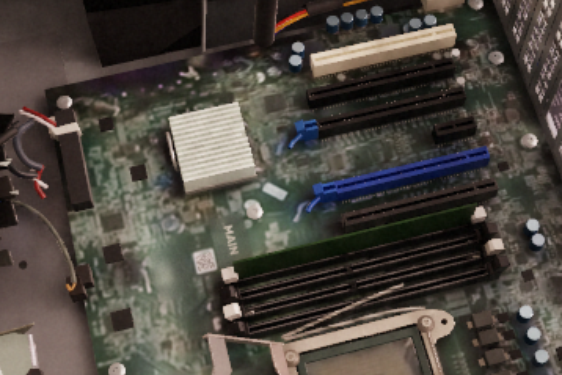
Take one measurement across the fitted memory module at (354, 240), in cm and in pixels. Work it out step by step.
True span ≈ 13.2 cm
Opposite edges: (233, 270), (473, 212)
Apparent span = √((473 − 233)² + (270 − 212)²) = 247 px
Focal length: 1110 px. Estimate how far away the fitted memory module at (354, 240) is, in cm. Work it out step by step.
Distance from the camera = focal length × true span / apparent span = 1110 × 13.2 / 247 = 59.3 cm
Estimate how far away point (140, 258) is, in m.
0.61
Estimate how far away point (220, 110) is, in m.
0.63
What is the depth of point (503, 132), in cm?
64.6
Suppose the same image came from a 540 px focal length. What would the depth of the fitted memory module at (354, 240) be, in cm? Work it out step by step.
Distance from the camera = focal length × true span / apparent span = 540 × 13.2 / 247 = 28.9 cm
